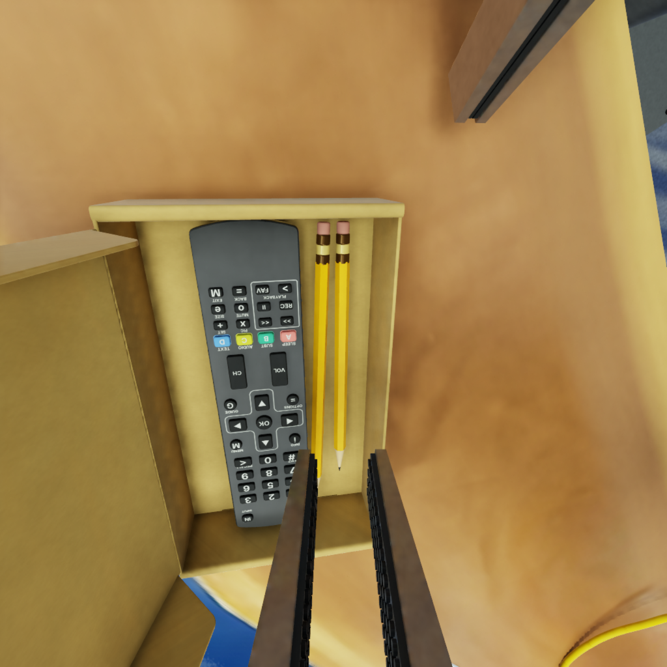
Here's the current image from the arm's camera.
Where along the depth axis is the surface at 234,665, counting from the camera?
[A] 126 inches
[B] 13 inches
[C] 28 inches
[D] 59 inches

B

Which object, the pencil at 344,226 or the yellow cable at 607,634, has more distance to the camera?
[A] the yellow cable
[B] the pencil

A

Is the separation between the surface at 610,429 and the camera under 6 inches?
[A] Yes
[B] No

B

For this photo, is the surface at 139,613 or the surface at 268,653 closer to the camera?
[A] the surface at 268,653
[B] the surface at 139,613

A

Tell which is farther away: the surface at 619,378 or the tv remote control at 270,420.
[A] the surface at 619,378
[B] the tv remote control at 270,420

A

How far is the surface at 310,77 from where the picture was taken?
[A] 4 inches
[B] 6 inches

B

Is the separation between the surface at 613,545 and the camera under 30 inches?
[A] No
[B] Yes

B

